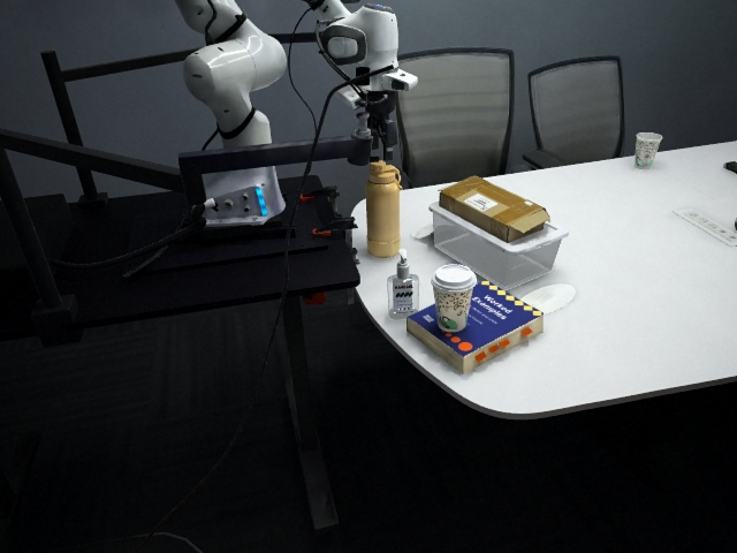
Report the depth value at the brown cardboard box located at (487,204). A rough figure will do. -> Approx. 1.5 m.
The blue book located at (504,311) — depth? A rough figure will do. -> Approx. 1.3 m.
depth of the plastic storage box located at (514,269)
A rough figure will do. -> Approx. 1.4 m.
